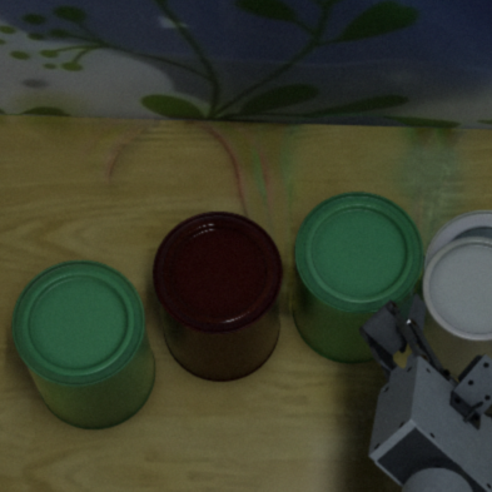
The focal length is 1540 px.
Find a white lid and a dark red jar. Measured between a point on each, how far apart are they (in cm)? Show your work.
White lid: at (485, 287), depth ≈ 121.6 cm
Dark red jar: at (261, 337), depth ≈ 125.6 cm
Difference across the image ≈ 18.4 cm
Depth difference = 125.6 − 121.6 = 4.0 cm
Straight-line distance = √(difference across the image² + depth difference²) = √(18.4² + 4.0²) = 18.8 cm
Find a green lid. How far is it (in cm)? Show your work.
Position in the image: (89, 328)
Edges: (21, 322), (135, 322)
Span in the image = 135 − 21 = 114 px
Real span ≈ 8.8 cm
Depth = focal length × real span ÷ span in the image = 1540 × 8.8 ÷ 114 = 118.9 cm
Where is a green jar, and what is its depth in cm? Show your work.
Position in the image: (133, 382)
Edges: (21, 358), (147, 331)
Span in the image = √((147 − 21)² + (358 − 331)²) = 129 px
Real span ≈ 9.9 cm
Depth = focal length × real span ÷ span in the image = 1540 × 9.9 ÷ 129 = 118.2 cm
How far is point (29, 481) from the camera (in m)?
1.290
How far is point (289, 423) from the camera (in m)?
1.316
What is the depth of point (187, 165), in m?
1.400
